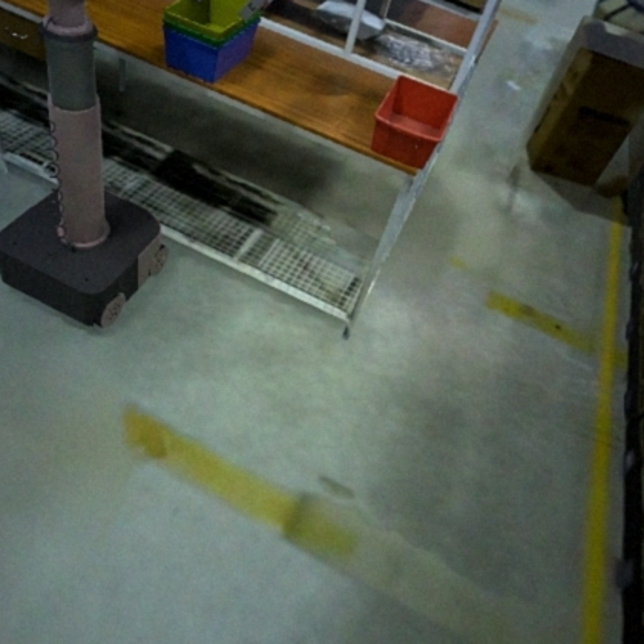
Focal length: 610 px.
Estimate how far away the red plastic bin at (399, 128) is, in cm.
192.6
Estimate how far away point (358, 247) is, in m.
2.793
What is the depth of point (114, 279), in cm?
221.9
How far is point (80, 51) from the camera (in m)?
1.775
